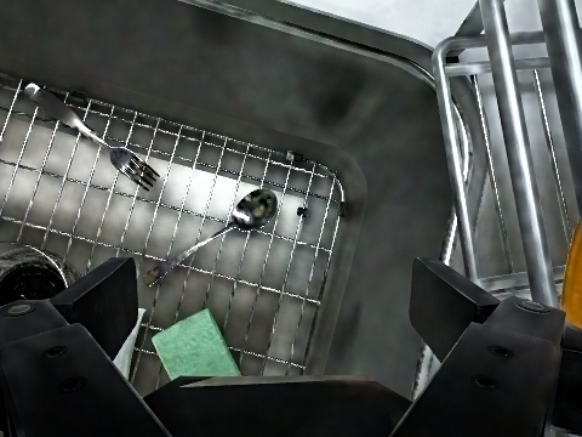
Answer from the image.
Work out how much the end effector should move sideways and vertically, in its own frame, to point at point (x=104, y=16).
5.2 in left, then 5.5 in up.
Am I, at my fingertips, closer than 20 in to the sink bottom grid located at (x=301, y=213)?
Yes.
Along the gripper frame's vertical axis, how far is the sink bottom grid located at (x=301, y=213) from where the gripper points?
1.6 in down.
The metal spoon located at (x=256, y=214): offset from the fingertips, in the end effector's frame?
0.6 in left, then 1.6 in down, then 12.3 in forward.
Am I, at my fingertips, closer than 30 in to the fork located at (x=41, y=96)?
Yes.
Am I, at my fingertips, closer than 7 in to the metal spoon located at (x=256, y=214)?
No.
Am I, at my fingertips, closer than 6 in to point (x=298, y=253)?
No.
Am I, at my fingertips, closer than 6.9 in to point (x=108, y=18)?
No.
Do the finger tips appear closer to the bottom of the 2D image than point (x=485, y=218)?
Yes.
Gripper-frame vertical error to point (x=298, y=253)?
3.6 in down.
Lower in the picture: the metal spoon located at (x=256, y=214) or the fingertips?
The fingertips.
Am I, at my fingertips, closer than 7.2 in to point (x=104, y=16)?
No.
